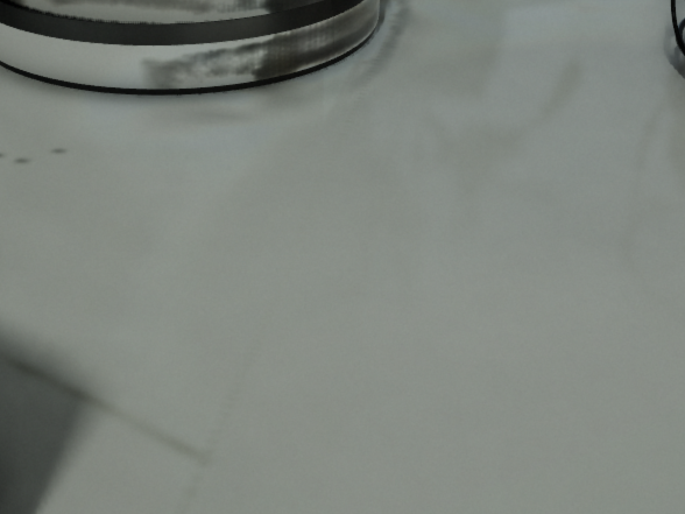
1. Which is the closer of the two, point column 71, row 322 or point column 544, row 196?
point column 71, row 322
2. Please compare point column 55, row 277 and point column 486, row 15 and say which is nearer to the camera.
point column 55, row 277
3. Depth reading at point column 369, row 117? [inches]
13.5in
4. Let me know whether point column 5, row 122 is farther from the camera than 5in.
yes
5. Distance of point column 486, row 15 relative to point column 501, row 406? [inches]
9.7in
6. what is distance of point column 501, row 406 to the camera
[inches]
8.7in
